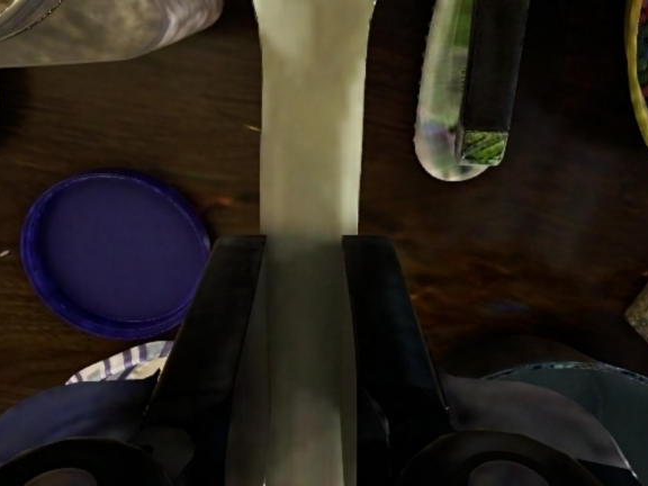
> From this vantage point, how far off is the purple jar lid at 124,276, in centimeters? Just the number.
31.5
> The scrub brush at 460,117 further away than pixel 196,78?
No.
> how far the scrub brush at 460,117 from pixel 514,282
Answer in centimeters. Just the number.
13.0
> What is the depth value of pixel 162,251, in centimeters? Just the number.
31.0
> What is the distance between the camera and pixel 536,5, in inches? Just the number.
10.4
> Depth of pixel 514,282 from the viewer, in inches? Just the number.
12.7
